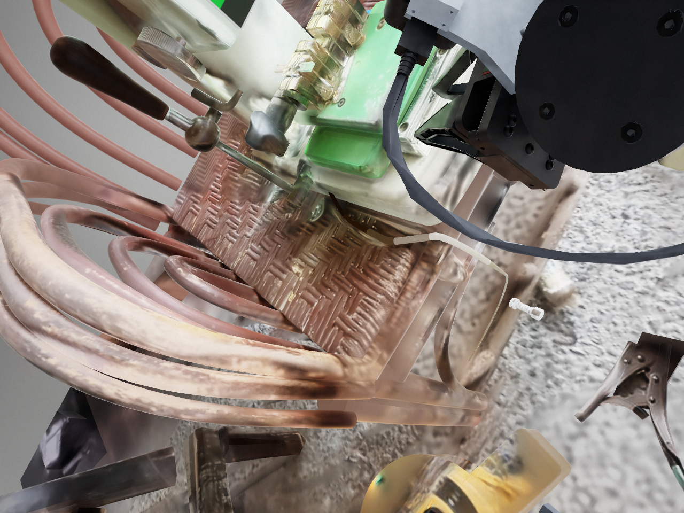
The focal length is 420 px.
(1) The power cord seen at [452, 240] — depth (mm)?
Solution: That's 387 mm.
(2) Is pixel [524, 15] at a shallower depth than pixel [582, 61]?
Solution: No.
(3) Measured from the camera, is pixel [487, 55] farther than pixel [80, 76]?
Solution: No.
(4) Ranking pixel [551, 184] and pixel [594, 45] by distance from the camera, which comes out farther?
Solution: Pixel [551, 184] sits farther back.
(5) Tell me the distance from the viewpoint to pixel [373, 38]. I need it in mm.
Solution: I'd estimate 398 mm.
